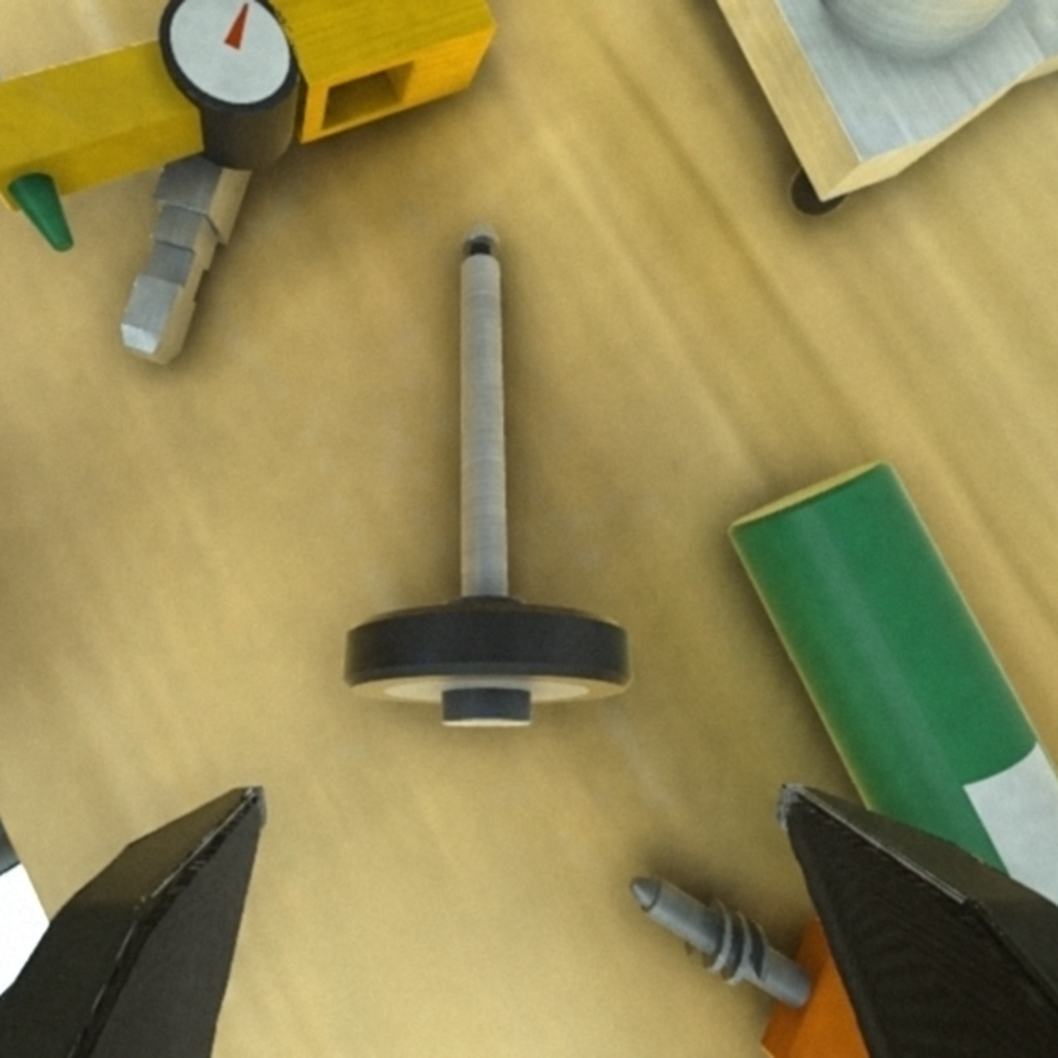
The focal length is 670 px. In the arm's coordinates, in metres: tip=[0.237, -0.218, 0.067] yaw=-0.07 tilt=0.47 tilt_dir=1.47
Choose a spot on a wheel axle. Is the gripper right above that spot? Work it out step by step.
Wheel axle: pixel (566, 654)
Spot straight below the gripper: (493, 730)
Error right in the picture ≈ 0.007 m
Error up in the picture ≈ 0.020 m
Picture right, in the arm's axes = (cos(yaw), sin(yaw)) = (cos(-0.07), sin(-0.07)) = (0.998, -0.070)
Picture up, in the arm's axes = (-sin(yaw), cos(yaw)) = (0.070, 0.998)
Move = error right * picture right + error up * picture up = 0.007 * (0.998, -0.070) + 0.020 * (0.070, 0.998) = (0.008, 0.019) m
New position = tip + move = (0.237, -0.218) + (0.008, 0.019) = (0.245, -0.199) m
Length of the move = sqrt(0.008^2 + 0.019^2) = 0.021 m
Lined up (within 0.02 m)? 0.021 >= 0.02, so no
